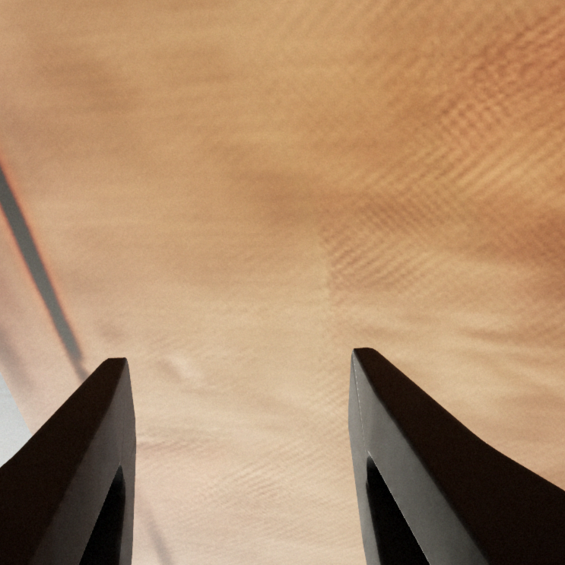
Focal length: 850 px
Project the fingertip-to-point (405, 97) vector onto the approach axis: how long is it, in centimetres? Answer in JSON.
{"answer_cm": 2.9}
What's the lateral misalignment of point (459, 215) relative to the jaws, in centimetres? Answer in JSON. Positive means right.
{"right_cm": 3.6}
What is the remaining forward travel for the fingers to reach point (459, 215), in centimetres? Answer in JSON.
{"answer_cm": 2.7}
